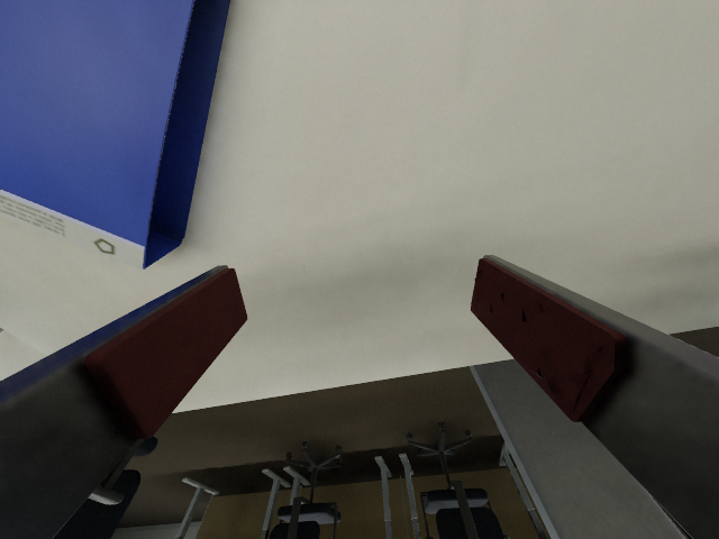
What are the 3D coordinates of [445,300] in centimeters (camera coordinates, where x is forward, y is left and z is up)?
(21.5, -8.6, -3.1)

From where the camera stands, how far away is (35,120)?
10.2cm

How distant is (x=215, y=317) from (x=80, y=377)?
0.029m

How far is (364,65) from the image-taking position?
0.395 ft

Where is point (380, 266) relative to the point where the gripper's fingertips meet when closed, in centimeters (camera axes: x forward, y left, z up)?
(11.3, -2.0, 1.0)

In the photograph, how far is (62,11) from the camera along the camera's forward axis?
0.086 meters

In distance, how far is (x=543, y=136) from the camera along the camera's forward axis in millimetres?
140

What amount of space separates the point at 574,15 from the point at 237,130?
194 millimetres

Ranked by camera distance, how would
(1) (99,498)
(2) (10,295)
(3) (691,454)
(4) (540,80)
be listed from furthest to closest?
(1) (99,498) → (2) (10,295) → (4) (540,80) → (3) (691,454)

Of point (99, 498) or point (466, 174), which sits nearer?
point (466, 174)

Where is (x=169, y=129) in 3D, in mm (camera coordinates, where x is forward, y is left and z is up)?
(134, 118, 87)

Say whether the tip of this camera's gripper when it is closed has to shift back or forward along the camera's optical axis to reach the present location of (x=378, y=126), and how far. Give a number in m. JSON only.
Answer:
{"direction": "forward", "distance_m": 0.057}

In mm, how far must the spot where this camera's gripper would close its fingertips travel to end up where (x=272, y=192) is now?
118

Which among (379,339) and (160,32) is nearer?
(160,32)

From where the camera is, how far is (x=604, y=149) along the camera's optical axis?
0.145 meters

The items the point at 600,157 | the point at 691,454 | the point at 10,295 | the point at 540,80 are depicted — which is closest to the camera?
the point at 691,454

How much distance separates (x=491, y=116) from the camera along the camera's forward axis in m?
0.134

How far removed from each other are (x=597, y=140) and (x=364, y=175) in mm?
154

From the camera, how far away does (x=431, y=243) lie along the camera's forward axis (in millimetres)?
181

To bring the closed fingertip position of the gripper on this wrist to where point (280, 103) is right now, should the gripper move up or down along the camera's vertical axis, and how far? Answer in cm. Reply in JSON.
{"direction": "up", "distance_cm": 10.7}

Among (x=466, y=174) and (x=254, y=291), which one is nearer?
(x=466, y=174)

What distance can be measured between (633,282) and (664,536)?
0.368 m

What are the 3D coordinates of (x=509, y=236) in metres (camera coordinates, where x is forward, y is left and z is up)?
(0.178, -0.124, 0.027)

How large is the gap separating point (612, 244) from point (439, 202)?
15.9 centimetres

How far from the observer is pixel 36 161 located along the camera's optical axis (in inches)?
4.32

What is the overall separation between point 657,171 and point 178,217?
0.350 meters

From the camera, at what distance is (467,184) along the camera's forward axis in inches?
6.13
